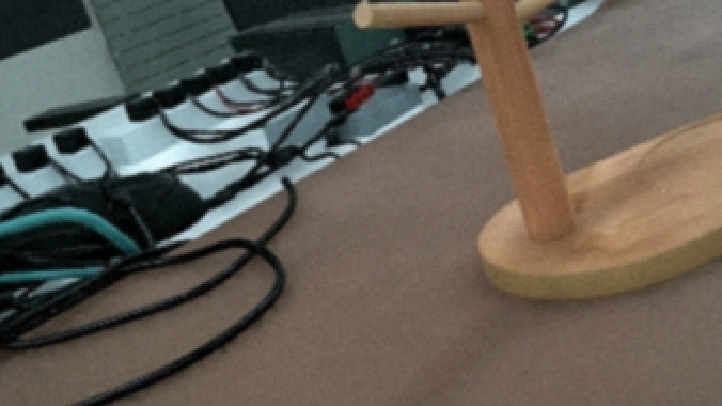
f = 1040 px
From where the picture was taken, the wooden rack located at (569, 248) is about 0.469 m away.
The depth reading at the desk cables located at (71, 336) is 0.611 m.
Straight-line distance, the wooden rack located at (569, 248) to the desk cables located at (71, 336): 0.300 m.
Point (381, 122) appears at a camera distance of 0.885 m.
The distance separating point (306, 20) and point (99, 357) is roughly 0.770 m.
